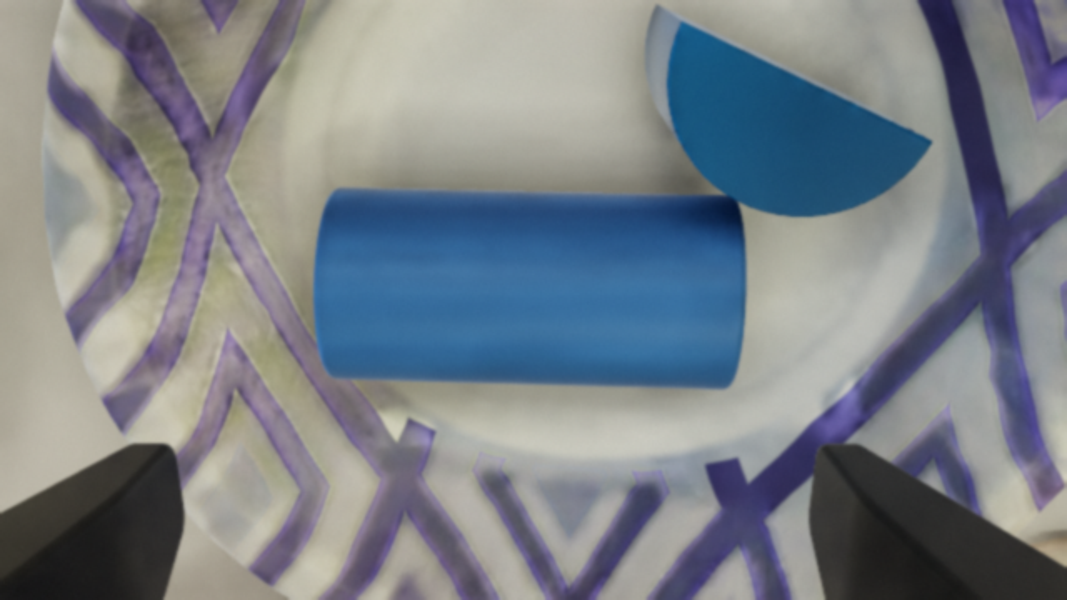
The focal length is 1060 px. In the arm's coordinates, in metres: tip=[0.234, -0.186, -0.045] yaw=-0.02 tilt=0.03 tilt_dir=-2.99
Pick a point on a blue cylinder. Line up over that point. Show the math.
Blue cylinder: pixel (400, 307)
Spot straight below the gripper: (514, 331)
Offset right in the picture ≈ -0.015 m
Offset up in the picture ≈ 0.004 m
Picture right, in the arm's axes = (cos(yaw), sin(yaw)) = (cos(-0.02), sin(-0.02)) = (1.000, -0.020)
Picture up, in the arm's axes = (-sin(yaw), cos(yaw)) = (0.020, 1.000)
Move = offset right × picture right + offset up × picture up = -0.015 × (1.000, -0.020) + 0.004 × (0.020, 1.000) = (-0.015, 0.004) m
Goal = tip + move = (0.234, -0.186) + (-0.015, 0.004) = (0.219, -0.182) m
Length of the move = √((-0.015)² + 0.004²) = 0.016 m
Lined up before the move (within 0.02 m)? 0.016 < 0.02, so yes
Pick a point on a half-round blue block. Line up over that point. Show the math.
Half-round blue block: pixel (817, 159)
Spot straight below the gripper: (514, 331)
Offset right in the picture ≈ 0.040 m
Offset up in the picture ≈ 0.025 m
Picture right, in the arm's axes = (cos(yaw), sin(yaw)) = (cos(-0.02), sin(-0.02)) = (1.000, -0.020)
Picture up, in the arm's axes = (-sin(yaw), cos(yaw)) = (0.020, 1.000)
Move = offset right × picture right + offset up × picture up = 0.040 × (1.000, -0.020) + 0.025 × (0.020, 1.000) = (0.041, 0.024) m
Goal = tip + move = (0.234, -0.186) + (0.041, 0.024) = (0.275, -0.162) m
Length of the move = √(0.041² + 0.024²) = 0.048 m
Lined up before the move (within 0.02 m)? 0.048 ≥ 0.02, so no
